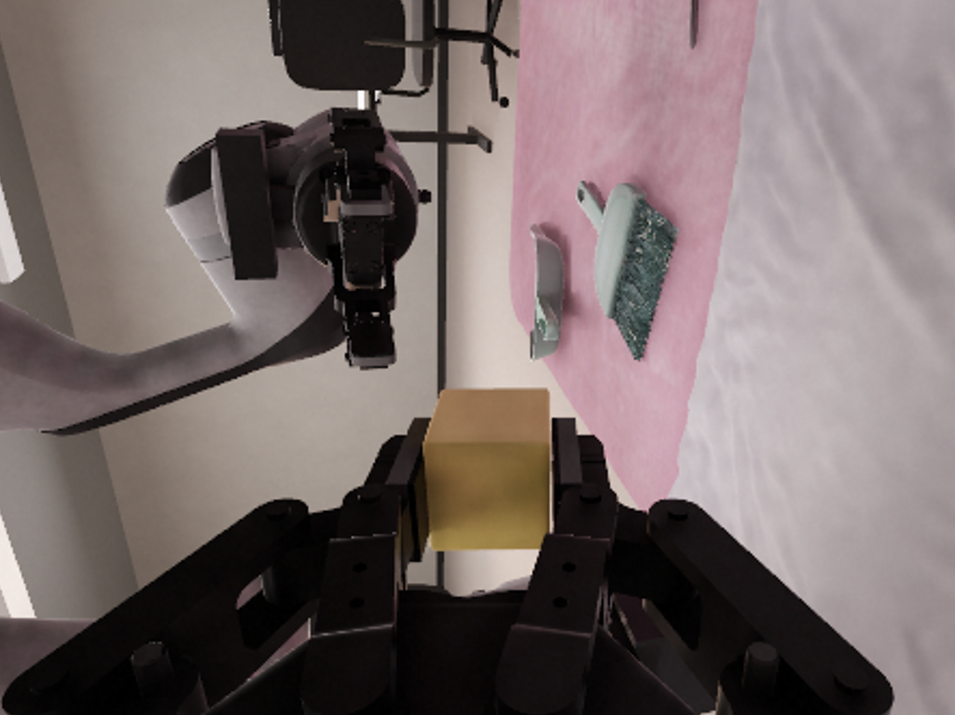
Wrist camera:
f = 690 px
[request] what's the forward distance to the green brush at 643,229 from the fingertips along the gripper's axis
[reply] 15.0 inches.
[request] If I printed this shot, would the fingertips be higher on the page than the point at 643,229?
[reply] No.
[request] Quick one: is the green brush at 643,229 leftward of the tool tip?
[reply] No.
